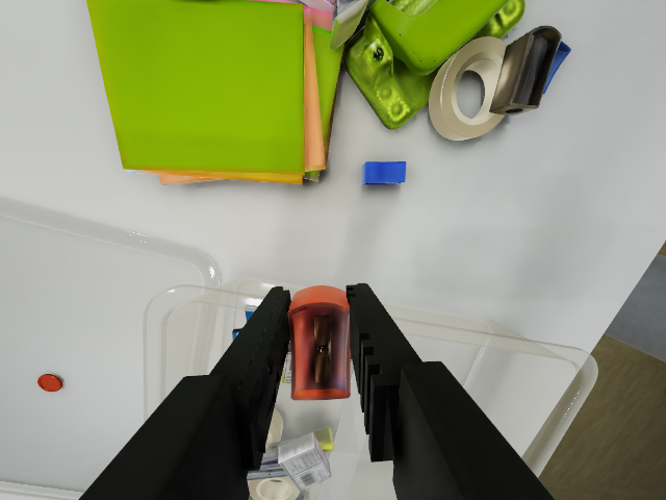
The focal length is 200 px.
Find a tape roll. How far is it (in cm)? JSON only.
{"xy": [443, 120], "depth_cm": 11.7}
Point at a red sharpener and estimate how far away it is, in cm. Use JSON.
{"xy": [314, 368], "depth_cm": 6.2}
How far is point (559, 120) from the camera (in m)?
0.133
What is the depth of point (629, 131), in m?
0.137
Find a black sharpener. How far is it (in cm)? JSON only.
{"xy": [520, 96], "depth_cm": 10.6}
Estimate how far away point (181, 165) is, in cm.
11.1
